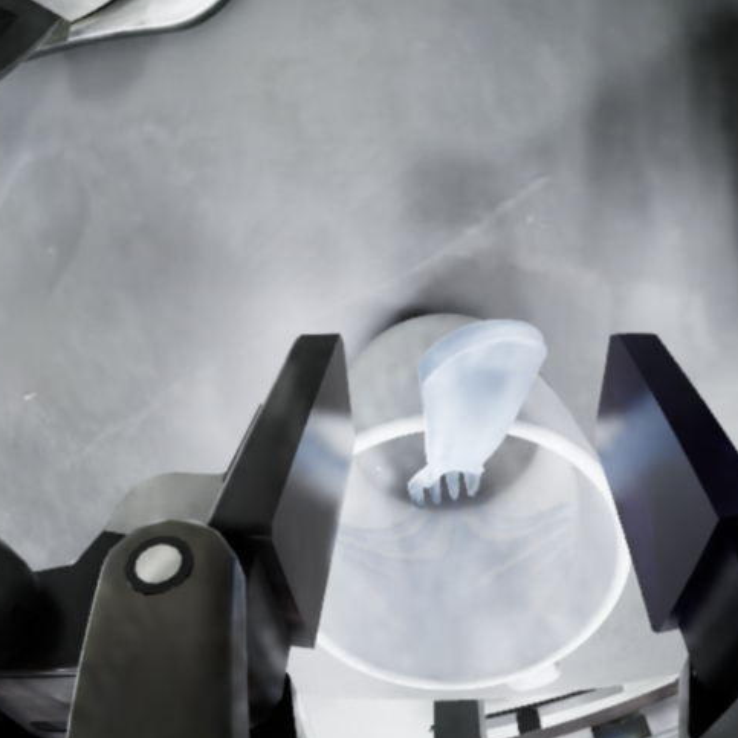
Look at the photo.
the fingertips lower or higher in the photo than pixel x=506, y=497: Higher.
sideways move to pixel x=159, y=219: 0.124 meters left.
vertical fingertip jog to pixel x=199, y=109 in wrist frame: 0.037 meters up.
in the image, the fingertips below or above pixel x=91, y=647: Above.
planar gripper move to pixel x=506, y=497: 0.021 meters right / 0.111 meters down.
